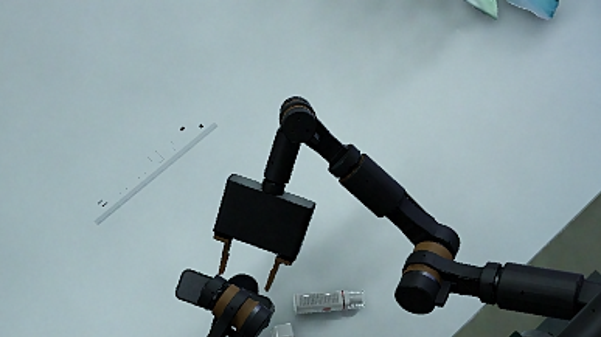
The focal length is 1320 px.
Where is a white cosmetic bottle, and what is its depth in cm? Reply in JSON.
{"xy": [320, 300], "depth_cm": 224.0}
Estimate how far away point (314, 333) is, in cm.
225.0
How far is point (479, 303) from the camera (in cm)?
229.6
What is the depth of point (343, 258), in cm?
230.4
